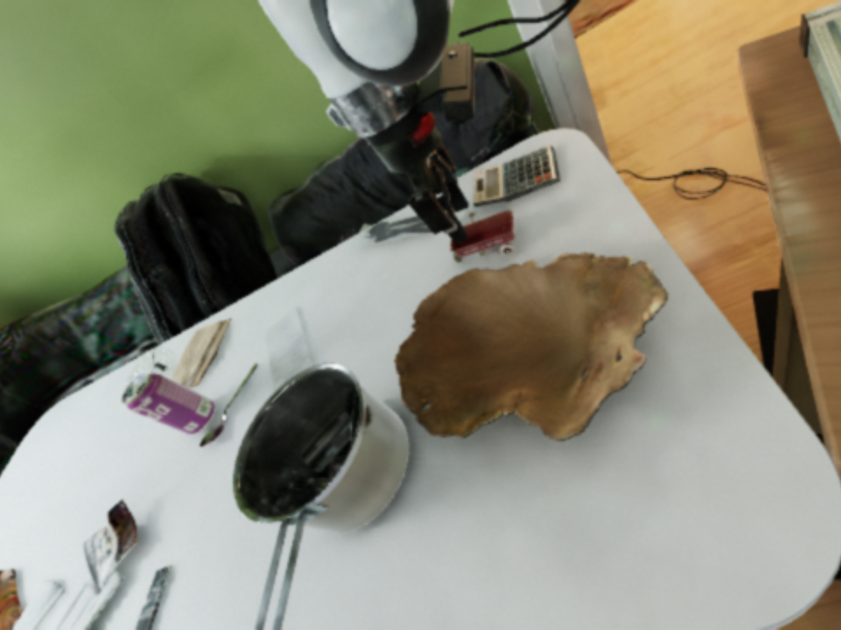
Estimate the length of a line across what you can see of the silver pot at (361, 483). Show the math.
Real span ≈ 15.3 cm
Edges: (240, 446), (342, 533)
Apparent span = √((342 − 240)² + (533 − 446)²) = 134 px
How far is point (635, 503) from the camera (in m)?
0.37
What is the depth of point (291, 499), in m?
0.51
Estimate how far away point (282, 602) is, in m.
0.34
